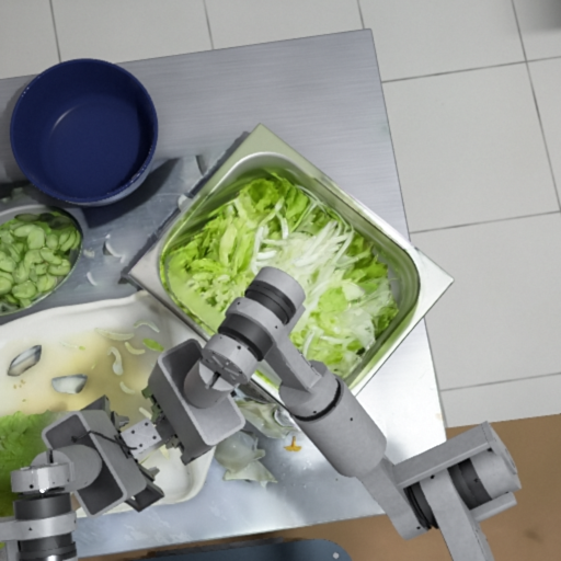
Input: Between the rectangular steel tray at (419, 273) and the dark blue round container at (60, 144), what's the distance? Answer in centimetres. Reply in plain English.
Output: It comes to 53 cm.
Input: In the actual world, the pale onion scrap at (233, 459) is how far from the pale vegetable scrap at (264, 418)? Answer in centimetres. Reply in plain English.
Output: Best guess: 7 cm.
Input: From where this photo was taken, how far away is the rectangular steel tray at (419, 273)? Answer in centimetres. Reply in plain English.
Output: It's about 131 cm away.
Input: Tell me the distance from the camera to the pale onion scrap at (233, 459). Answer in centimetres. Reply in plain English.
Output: It's 136 cm away.
